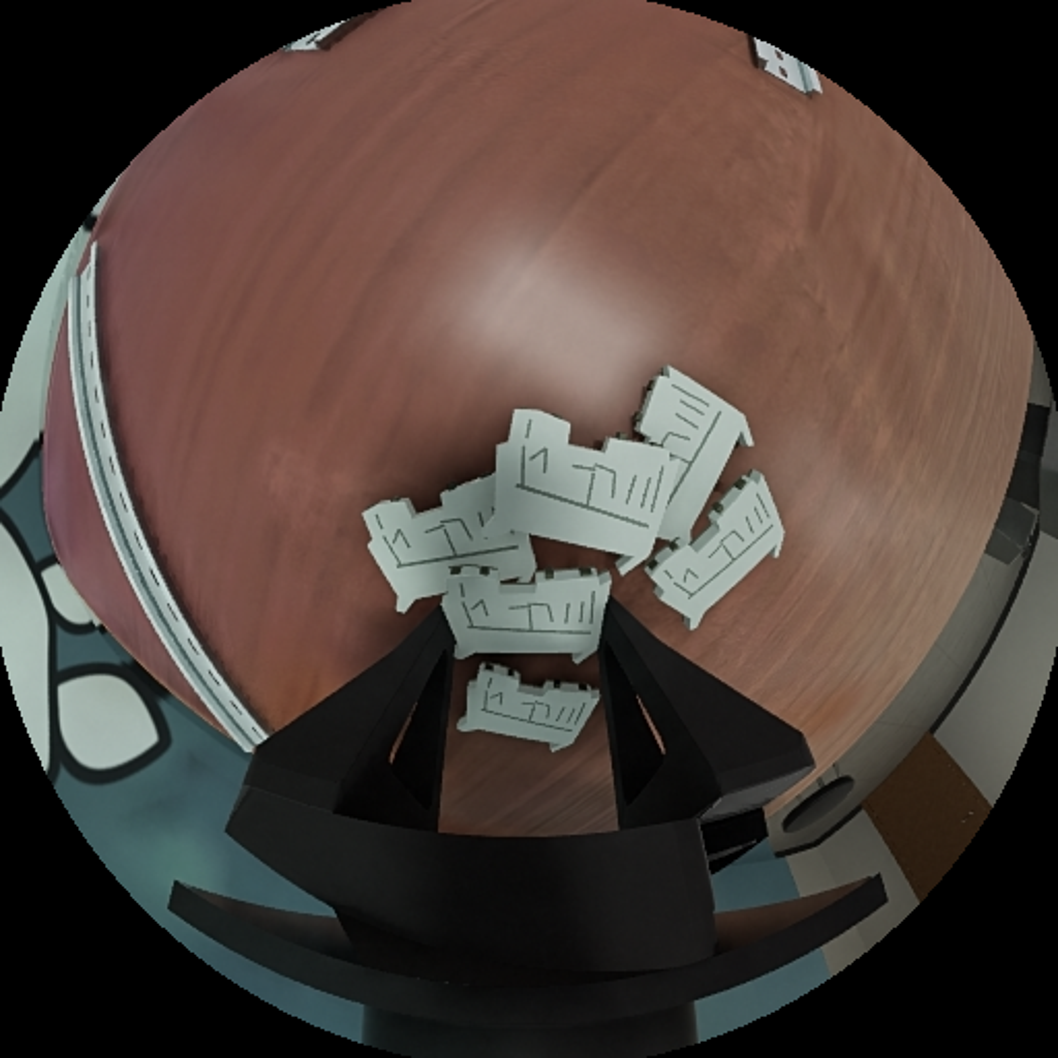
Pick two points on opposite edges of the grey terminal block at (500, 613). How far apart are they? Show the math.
Physical size ≈ 4.6 cm
Endpoints: (444, 612), (603, 615)
Apparent size = sqrt((603 - 444)^2 + (615 - 612)^2) = 159 px
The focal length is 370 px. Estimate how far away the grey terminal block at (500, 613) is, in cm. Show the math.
Distance = focal length * physical size / apparent size = 370 * 4.6 / 159 = 10.7 cm
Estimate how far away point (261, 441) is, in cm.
9.9
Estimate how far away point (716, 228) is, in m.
0.080
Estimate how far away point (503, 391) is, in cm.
9.8
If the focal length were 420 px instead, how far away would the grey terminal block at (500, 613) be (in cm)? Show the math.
Distance = focal length * physical size / apparent size = 420 * 4.6 / 159 = 12.2 cm
